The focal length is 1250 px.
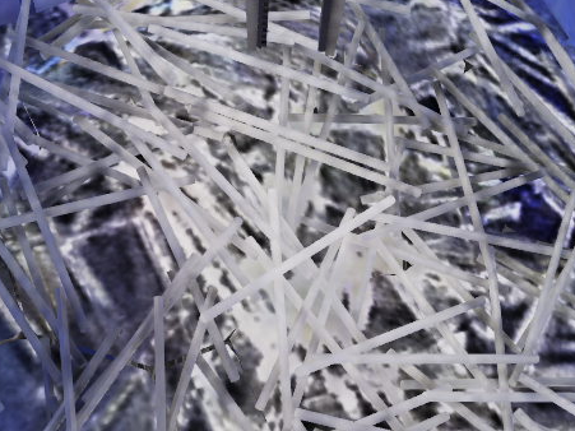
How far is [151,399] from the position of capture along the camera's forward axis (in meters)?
0.532

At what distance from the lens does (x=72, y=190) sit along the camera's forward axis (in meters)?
0.588

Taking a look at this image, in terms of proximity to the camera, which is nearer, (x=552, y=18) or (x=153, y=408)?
(x=153, y=408)

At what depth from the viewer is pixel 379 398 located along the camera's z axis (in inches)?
21.58

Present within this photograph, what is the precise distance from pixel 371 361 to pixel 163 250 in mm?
107

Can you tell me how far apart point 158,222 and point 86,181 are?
0.137 feet

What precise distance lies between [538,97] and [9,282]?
12.20 inches

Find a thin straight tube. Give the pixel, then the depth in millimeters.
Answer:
(134, 161), 580 millimeters

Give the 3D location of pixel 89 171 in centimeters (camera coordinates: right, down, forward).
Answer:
(-9.2, -2.0, 58.4)

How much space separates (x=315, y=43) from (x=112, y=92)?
105 millimetres

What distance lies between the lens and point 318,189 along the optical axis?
61.3cm

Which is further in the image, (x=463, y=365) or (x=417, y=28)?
(x=417, y=28)

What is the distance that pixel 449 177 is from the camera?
65.5 cm

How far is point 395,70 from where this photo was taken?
0.638 meters

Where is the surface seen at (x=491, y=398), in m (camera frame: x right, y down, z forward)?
(0.092, 0.082, 0.564)

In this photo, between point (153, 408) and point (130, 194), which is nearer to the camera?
point (153, 408)

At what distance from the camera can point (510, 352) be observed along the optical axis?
611 millimetres

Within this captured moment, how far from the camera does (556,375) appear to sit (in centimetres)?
61.3
